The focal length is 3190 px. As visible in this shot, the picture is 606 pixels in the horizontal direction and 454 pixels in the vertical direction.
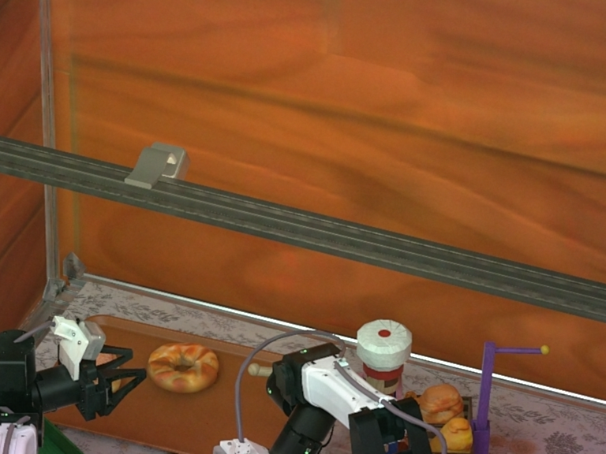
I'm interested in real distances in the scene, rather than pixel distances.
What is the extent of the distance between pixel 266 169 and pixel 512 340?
1.483 ft

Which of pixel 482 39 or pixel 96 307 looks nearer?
pixel 482 39

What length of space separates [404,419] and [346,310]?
839 mm

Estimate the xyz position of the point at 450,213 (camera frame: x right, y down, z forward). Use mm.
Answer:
(219, -19, 4725)

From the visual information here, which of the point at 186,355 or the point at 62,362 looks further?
the point at 186,355

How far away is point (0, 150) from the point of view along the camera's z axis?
11.652 feet

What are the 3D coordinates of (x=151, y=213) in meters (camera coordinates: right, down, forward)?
(-0.234, -0.020, 4.935)

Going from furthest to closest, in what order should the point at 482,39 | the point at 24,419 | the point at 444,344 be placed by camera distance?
the point at 444,344 → the point at 482,39 → the point at 24,419

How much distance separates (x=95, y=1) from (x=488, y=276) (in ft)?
4.917

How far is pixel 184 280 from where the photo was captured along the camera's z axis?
498.5 cm

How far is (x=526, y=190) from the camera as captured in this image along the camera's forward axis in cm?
464.9

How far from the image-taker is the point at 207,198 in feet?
11.432

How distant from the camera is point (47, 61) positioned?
481.7 centimetres

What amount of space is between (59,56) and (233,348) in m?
0.515

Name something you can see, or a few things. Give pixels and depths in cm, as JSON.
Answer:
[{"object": "toy", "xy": [382, 347], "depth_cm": 434.1}, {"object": "pole", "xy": [483, 391], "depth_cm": 441.4}, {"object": "curved bread", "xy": [171, 353], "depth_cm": 480.5}]

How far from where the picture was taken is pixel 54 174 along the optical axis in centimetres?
354.9

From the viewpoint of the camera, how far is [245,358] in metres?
4.840

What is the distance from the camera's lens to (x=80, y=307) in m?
4.939
